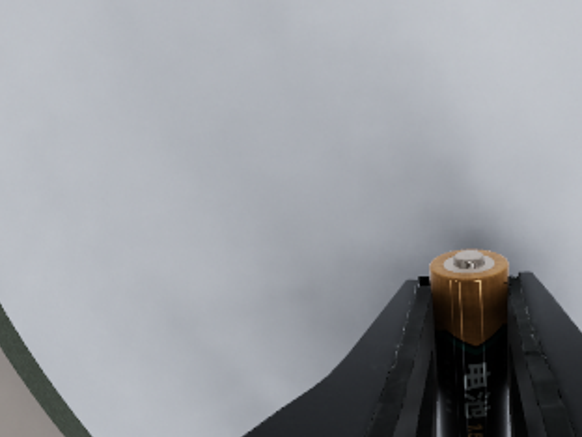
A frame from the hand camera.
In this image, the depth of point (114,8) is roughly 11.7 cm.
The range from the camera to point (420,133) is 10.1 cm.
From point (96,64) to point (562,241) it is 12.0 cm.
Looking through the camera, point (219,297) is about 13.2 cm away.
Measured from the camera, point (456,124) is 9.7 cm away.
